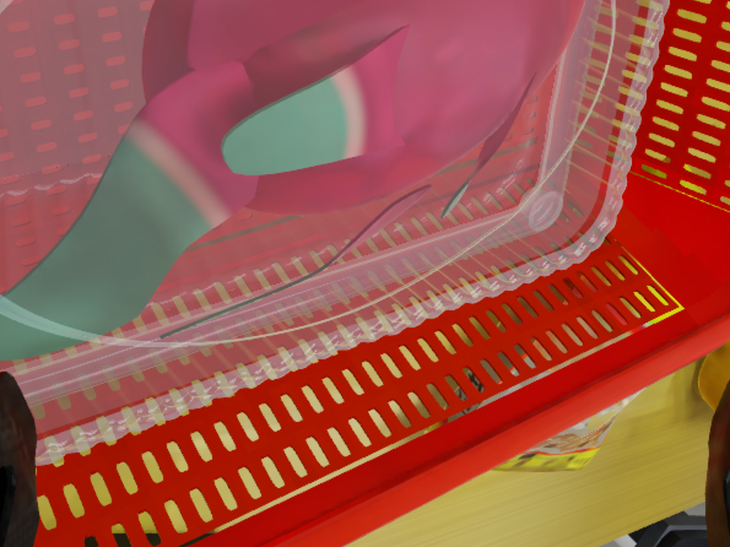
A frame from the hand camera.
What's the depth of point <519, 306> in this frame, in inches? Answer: 11.5 inches
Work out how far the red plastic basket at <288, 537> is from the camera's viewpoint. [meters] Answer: 0.227 meters
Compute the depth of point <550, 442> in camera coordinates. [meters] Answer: 0.413 meters
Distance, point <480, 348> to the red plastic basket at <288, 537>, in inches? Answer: 3.5 inches
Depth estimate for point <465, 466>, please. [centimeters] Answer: 25.5 centimeters
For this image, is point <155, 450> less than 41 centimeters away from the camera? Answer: yes
